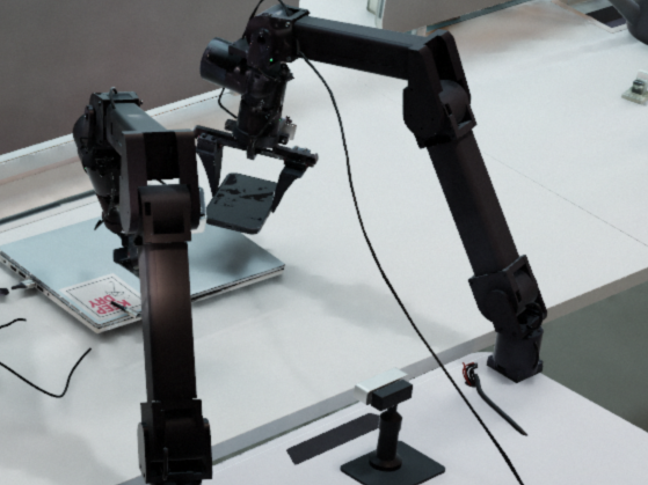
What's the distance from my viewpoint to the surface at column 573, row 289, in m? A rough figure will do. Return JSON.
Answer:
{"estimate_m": 4.0}
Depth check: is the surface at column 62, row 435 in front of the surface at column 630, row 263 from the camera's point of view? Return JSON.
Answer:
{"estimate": true}
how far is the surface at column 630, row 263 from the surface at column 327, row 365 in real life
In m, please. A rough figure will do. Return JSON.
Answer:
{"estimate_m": 0.6}
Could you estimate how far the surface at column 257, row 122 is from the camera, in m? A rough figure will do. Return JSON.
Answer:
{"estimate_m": 3.9}
